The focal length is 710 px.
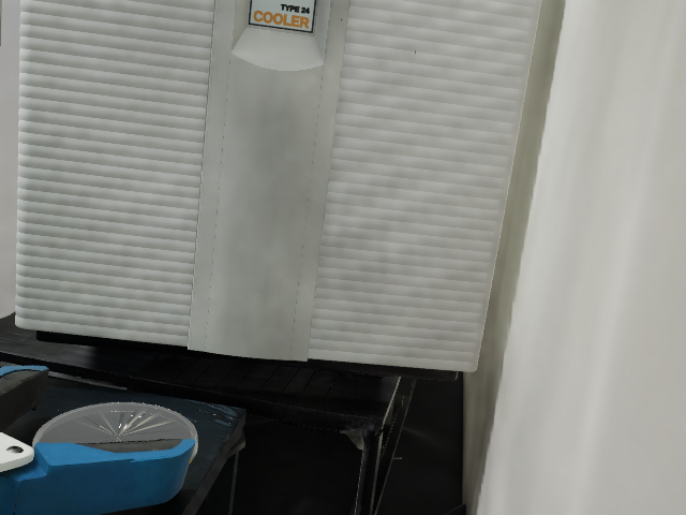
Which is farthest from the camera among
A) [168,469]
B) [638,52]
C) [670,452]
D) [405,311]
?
[405,311]

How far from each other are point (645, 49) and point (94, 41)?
1.145 ft

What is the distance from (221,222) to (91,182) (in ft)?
0.296

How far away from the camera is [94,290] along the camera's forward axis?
48.9 cm

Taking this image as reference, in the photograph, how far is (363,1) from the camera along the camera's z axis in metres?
0.454

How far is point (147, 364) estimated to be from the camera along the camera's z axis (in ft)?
1.885

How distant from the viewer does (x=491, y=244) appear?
499mm

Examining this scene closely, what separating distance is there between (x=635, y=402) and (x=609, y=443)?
2.4cm

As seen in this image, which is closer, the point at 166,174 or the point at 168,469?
the point at 168,469

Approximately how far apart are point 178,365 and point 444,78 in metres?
0.310

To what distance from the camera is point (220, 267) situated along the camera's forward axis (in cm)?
48.5

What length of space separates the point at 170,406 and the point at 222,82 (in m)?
0.226

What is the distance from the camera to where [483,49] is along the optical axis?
0.468 m

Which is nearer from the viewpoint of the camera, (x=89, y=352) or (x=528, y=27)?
(x=528, y=27)

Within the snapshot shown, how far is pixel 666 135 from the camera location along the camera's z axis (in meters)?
0.190

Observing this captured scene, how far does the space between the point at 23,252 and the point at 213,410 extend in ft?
0.558

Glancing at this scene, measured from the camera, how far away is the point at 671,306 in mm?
165

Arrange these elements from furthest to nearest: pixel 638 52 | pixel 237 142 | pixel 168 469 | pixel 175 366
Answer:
pixel 175 366 > pixel 237 142 > pixel 168 469 > pixel 638 52

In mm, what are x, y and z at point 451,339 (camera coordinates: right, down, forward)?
(79, 60, 512)

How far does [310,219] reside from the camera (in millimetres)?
482

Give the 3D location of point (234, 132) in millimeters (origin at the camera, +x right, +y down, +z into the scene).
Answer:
(-72, -82, 465)

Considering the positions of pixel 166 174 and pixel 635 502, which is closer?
pixel 635 502

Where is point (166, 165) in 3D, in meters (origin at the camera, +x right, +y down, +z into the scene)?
(-0.118, -0.061, 0.471)
